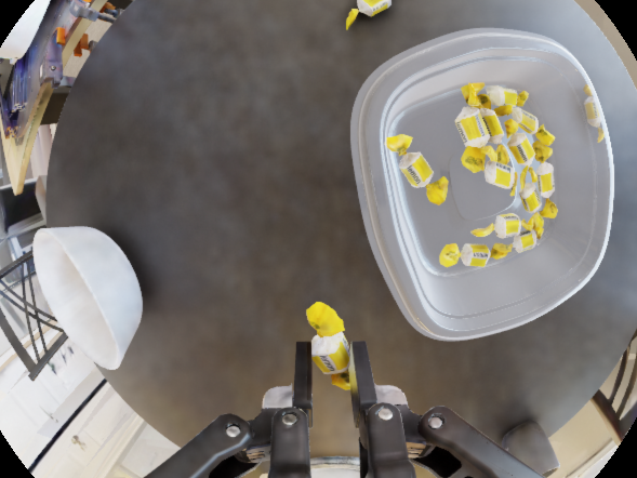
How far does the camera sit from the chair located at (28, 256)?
Approximately 54.9 centimetres

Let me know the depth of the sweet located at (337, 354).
Approximately 10.5 centimetres

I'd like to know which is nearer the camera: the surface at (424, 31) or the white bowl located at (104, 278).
The surface at (424, 31)

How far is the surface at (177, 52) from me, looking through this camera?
Approximately 14.4 centimetres

